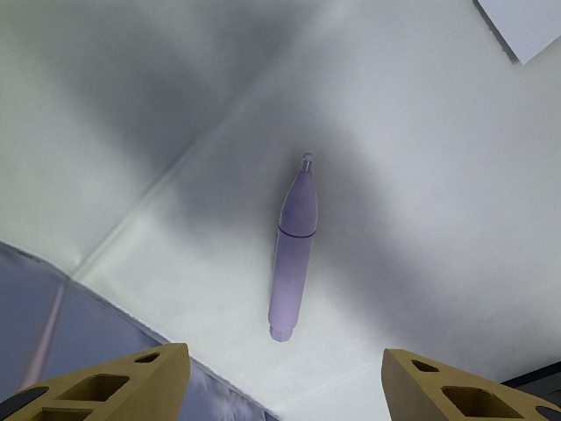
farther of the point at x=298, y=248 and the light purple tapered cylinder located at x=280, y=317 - The light purple tapered cylinder located at x=280, y=317
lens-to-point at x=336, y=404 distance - 10 inches
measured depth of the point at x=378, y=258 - 7 inches
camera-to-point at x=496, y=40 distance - 5 inches
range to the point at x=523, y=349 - 8 inches
